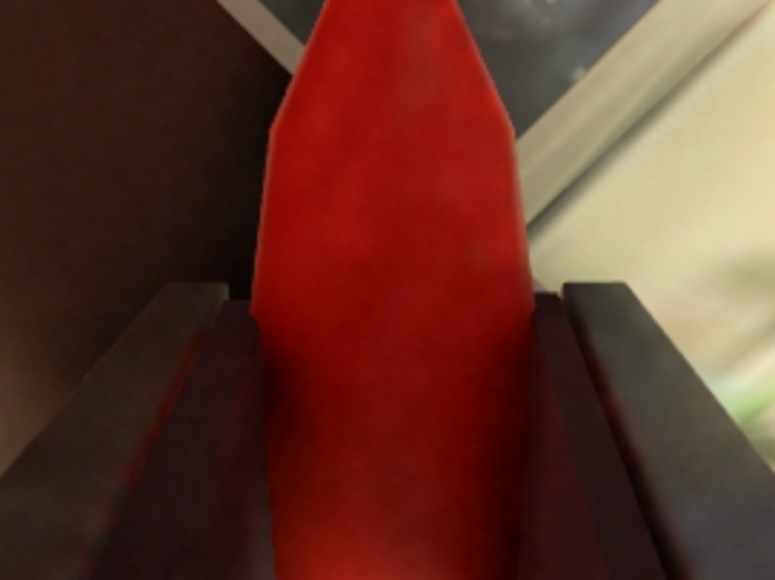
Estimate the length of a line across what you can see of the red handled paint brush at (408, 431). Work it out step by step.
True size ≈ 1.6 cm
Edge pixels: (265, 431), (528, 431)
Size in the image = 528 - 265 = 263 px
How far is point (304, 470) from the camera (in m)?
0.067
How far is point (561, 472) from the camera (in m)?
0.051
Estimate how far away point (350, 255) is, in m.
0.060
